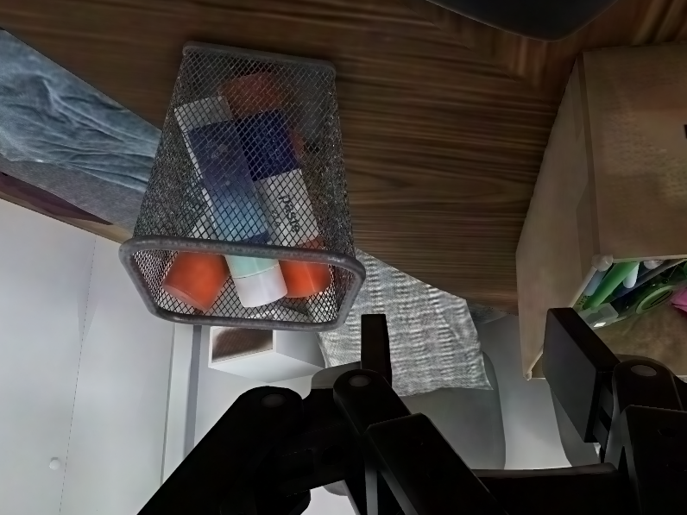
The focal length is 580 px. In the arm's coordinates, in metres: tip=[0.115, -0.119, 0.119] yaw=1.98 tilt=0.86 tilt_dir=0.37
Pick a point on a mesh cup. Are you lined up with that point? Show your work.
Mesh cup: pixel (312, 100)
Going straight down, the gripper lands at: (449, 8)
Gap right in the picture ≈ -0.057 m
Gap up in the picture ≈ -0.080 m
Picture right, in the arm's axes = (cos(yaw), sin(yaw)) = (cos(1.98), sin(1.98)) = (-0.398, 0.917)
Picture up, in the arm's axes = (-sin(yaw), cos(yaw)) = (-0.917, -0.398)
Move = gap right * picture right + gap up * picture up = -0.057 * (-0.398, 0.917) + (-0.080) * (-0.917, -0.398) = (0.096, -0.020) m
Goal = tip + move = (0.115, -0.119) + (0.096, -0.020) = (0.211, -0.139) m
Length of the move = sqrt(0.096^2 + (-0.020)^2) = 0.098 m
Lined up (within 0.02 m)? 0.098 >= 0.02, so no
